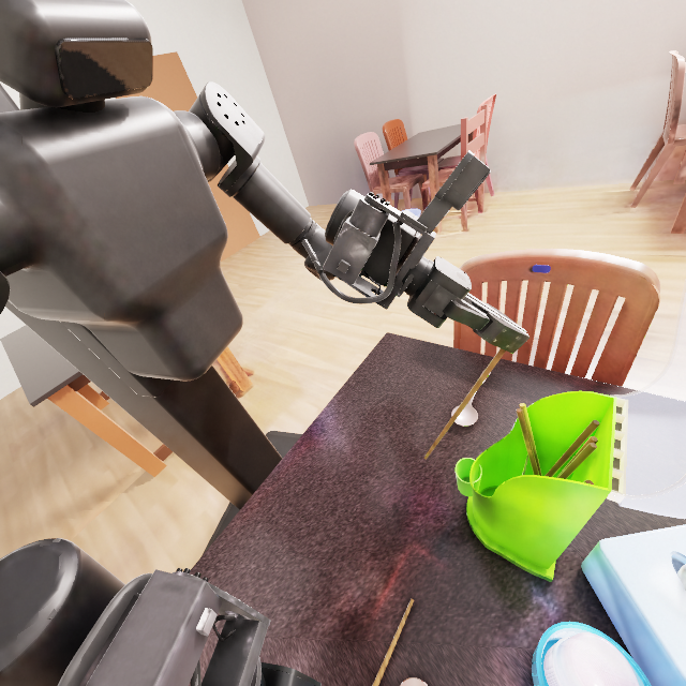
**Question:** Which is the more faraway one, the chair near (583, 264) or the chopstick near (496, 359)?
**Answer:** the chair

**Question:** Is it the spot at (383, 518) or the spot at (480, 683) that's farther from the camera?
**Answer:** the spot at (383, 518)

**Question:** Straight-line distance, the spot at (97, 59) to the chair near (583, 264)? Give it in m.
**Answer:** 0.789 m

